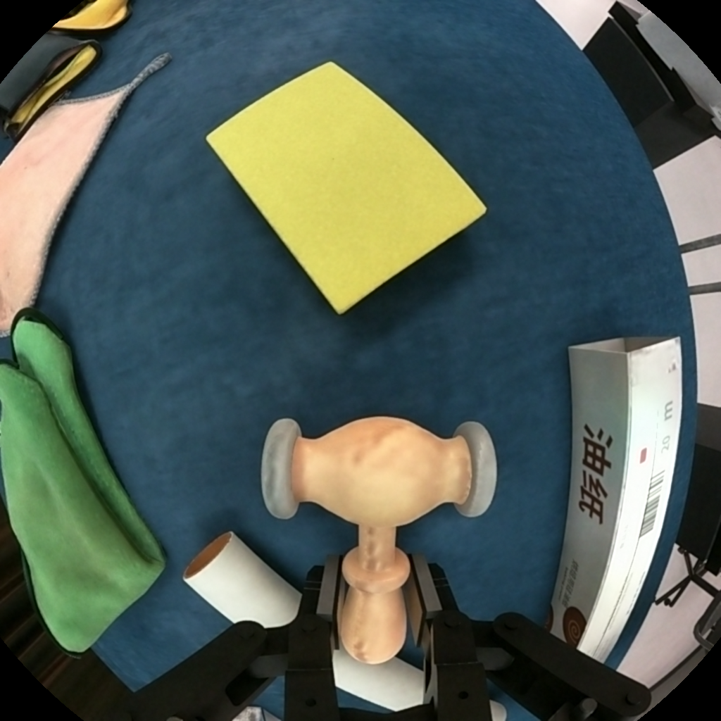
### Which has the larger distance to the camera, the green cloth near (87, 532) or the wooden mallet near (355, 474)?
That's the green cloth.

### How far off is the green cloth near (87, 532) from the long white box near (631, 377)?
Around 264 millimeters, point to point.

### In this picture, how far from the camera is the yellow sponge near (293, 147)?
97 millimeters from the camera.

### Given 40 millimeters, is the point at (429, 213) nearer the camera than that?
No

### Tell me if the point at (488, 438) is nearer to the camera than 63 millimeters.
No

